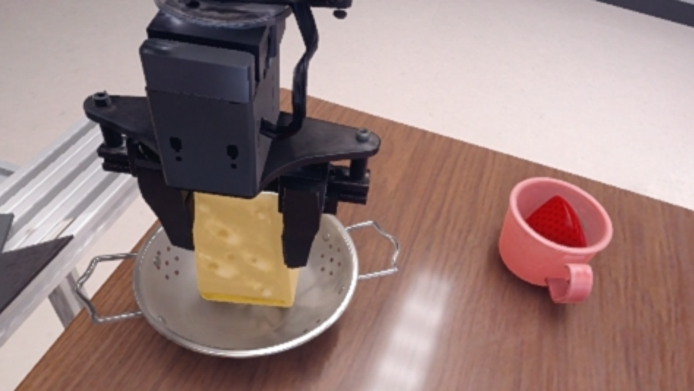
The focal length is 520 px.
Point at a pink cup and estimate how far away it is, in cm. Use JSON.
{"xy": [561, 265], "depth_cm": 28.7}
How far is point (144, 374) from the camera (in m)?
0.24
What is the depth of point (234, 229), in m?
0.21
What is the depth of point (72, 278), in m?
0.41
